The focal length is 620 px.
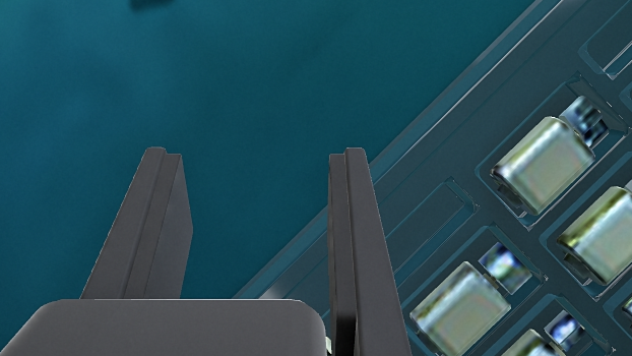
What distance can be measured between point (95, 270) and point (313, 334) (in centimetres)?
6.5

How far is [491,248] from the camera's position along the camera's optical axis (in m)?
0.198

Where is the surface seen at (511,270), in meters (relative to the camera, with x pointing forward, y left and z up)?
(0.191, -0.060, -0.028)

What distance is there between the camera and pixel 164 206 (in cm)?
11.3

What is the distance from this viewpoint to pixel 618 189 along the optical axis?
0.194m

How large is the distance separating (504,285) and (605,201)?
0.041 metres

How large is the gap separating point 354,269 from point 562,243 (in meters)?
0.118

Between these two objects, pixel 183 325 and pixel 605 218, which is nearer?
pixel 183 325

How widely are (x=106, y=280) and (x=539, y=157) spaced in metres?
0.137

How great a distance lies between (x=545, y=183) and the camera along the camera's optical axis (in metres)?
0.189

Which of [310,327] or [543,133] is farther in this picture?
[543,133]

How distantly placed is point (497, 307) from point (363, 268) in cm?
10.5

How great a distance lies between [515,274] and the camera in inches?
7.53

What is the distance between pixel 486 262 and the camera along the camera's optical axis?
0.639 feet

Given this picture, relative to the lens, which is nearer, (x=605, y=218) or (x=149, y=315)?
(x=149, y=315)

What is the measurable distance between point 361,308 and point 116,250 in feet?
0.137

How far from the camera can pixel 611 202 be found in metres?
0.193

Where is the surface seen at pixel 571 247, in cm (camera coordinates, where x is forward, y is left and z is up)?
(19.2, -7.8, -2.1)

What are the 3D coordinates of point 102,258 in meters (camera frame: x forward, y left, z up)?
(0.102, 0.035, -0.013)

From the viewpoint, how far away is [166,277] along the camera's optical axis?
0.112m

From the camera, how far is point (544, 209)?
0.193m
